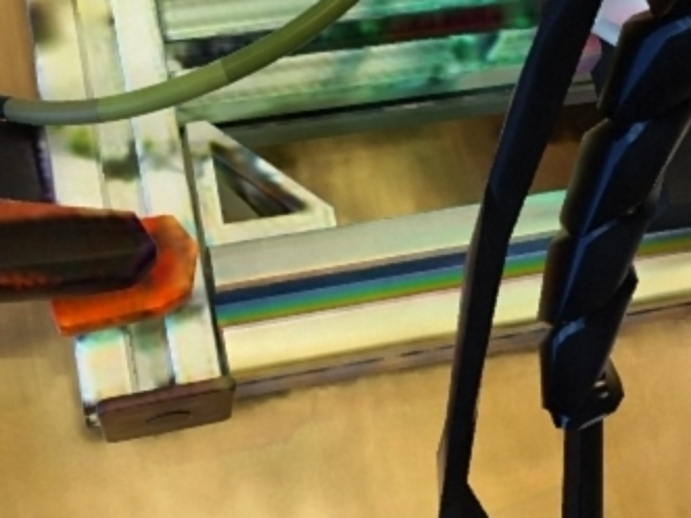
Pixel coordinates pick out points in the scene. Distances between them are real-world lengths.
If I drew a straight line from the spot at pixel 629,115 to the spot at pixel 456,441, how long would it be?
Close to 5 cm.
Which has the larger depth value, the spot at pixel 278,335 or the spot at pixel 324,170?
I think the spot at pixel 324,170.
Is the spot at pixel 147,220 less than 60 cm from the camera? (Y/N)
Y
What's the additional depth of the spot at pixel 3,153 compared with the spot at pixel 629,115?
Something like 20 cm.
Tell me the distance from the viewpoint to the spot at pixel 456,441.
Roughly 15 cm from the viewpoint.
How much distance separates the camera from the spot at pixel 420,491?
35 cm, roughly.
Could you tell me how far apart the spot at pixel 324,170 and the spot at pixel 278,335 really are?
I'd say 8 cm.
